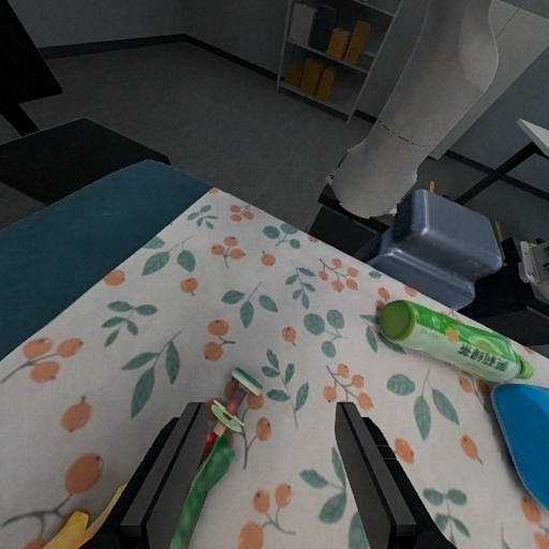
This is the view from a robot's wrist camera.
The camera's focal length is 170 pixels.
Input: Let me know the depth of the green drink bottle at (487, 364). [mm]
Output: I'd estimate 232 mm.
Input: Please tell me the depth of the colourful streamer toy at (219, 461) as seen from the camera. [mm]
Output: Maybe 177 mm.
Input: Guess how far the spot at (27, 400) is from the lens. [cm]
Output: Close to 17.4 cm.
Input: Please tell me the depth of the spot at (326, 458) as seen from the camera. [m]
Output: About 0.196 m.
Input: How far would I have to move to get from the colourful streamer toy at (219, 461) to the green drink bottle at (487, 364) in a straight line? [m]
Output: roughly 0.353 m
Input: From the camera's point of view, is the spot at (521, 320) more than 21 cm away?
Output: yes
